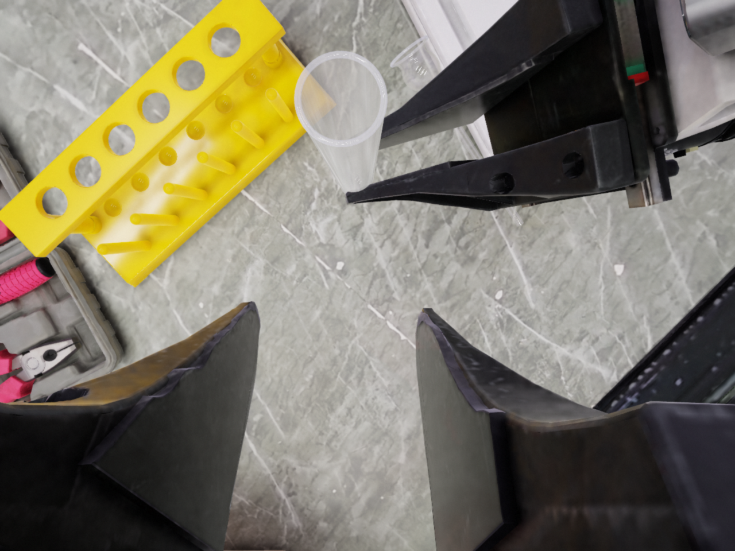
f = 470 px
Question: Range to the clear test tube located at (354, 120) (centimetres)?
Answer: 15.0

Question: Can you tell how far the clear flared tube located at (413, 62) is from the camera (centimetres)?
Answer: 36.9

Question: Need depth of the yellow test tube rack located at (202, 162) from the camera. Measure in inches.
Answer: 12.9

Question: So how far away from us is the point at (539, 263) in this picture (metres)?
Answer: 0.416

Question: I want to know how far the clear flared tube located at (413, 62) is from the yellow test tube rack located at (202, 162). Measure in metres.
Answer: 0.179

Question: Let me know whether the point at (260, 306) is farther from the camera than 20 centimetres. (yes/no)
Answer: Yes.

